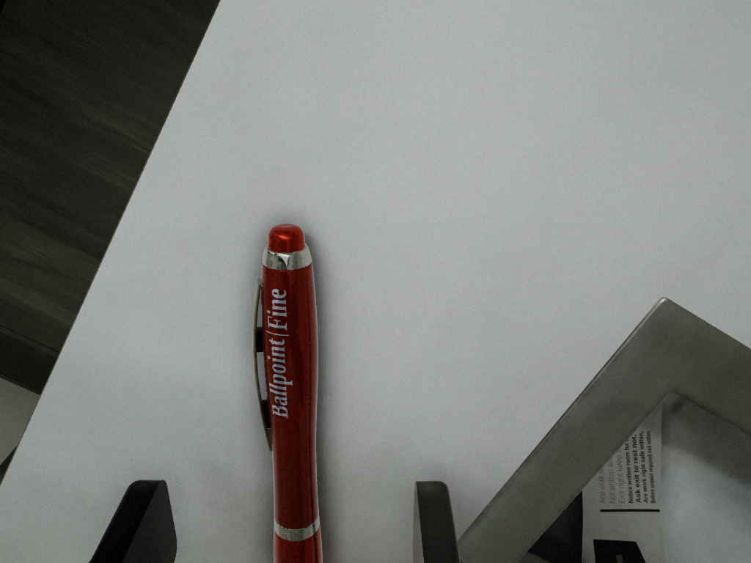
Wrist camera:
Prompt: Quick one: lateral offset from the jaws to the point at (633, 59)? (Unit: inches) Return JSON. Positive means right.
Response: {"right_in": 2.8}

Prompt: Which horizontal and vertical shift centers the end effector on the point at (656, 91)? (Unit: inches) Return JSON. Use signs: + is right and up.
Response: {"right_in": 3.0, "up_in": 3.3}

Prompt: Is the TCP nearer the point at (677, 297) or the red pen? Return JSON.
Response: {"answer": "red pen"}

